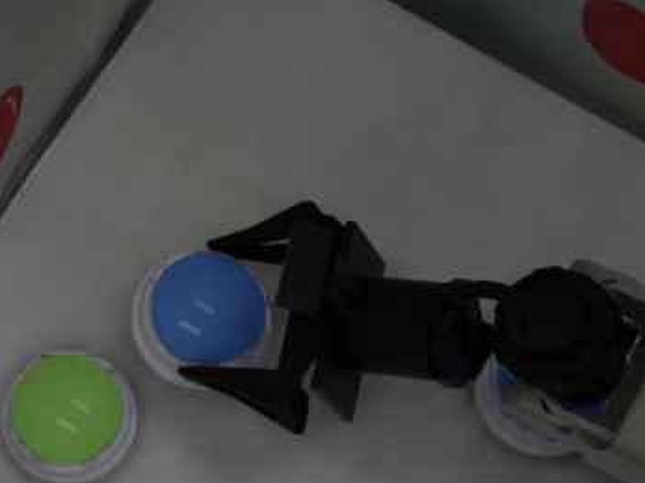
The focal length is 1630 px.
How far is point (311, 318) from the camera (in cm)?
92.7
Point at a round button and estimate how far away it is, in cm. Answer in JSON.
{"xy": [179, 300], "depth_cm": 97.8}
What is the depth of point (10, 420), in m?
1.030
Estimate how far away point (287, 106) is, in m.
1.104
